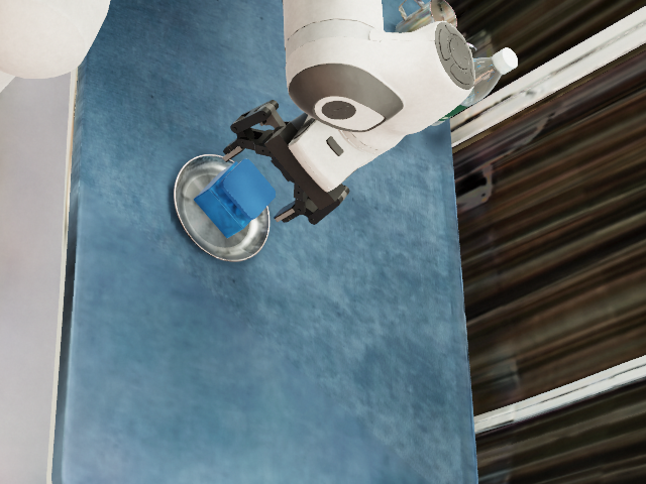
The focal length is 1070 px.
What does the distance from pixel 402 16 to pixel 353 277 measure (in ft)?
1.482

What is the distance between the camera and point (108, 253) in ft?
3.854

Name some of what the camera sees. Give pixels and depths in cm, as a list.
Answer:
- blue block (241, 188): 125.2 cm

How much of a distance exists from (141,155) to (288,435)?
14.46 inches

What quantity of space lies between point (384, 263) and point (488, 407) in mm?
425

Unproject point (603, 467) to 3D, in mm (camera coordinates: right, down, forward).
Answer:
(362, 291, 1386)

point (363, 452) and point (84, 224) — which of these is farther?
point (363, 452)

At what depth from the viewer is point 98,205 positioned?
1.188 metres

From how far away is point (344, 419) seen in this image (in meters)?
1.310

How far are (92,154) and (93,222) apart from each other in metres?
0.082

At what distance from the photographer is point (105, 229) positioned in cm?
118.3

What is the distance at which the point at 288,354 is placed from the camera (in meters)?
1.289

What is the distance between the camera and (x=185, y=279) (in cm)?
122.9

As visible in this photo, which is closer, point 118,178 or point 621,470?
point 118,178

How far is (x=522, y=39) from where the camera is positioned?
1.693 metres

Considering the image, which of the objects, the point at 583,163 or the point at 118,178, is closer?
the point at 118,178

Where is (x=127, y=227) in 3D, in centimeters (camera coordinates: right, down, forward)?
(-21.9, -1.6, 120.3)

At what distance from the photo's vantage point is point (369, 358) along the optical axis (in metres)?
1.372
